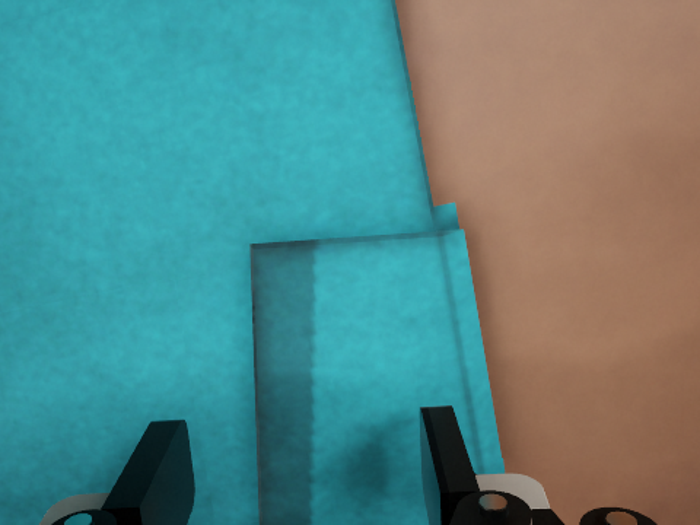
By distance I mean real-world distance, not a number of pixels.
The point at x=0, y=327 lies at a distance from the point at x=448, y=477 of about 13.4 cm.
From the lens, the point at x=448, y=477 is about 12.6 cm away.
From where the picture was taken, the point at x=83, y=293 is about 19.0 cm away.
From the look of it, the point at x=104, y=75 is 17.7 cm from the camera.
The z-distance from the camera to the point at x=359, y=104 is 17.8 cm.
The point at x=250, y=486 is at a depth of 19.9 cm.
The estimated depth of the point at x=0, y=327 from the camera is 19.2 cm.
